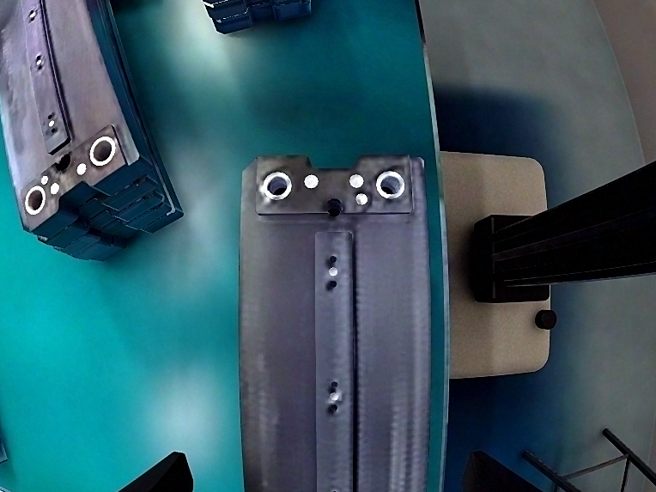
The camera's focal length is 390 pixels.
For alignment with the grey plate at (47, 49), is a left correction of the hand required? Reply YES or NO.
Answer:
YES
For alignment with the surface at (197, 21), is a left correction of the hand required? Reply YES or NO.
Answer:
YES
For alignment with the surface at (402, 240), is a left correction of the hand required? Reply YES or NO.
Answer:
NO
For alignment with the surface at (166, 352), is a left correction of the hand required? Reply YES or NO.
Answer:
YES
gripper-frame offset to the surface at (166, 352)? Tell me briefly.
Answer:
Shift 73 mm left, 12 mm down and 74 mm forward.
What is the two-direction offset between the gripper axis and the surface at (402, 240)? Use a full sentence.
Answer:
It's 21 mm right and 55 mm up in the gripper's frame.
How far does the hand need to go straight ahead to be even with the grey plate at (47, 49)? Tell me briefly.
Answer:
Estimated 64 mm.
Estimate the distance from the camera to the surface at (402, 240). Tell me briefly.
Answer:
About 106 mm.
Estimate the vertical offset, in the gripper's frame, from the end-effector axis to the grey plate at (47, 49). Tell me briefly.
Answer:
It's 123 mm up.
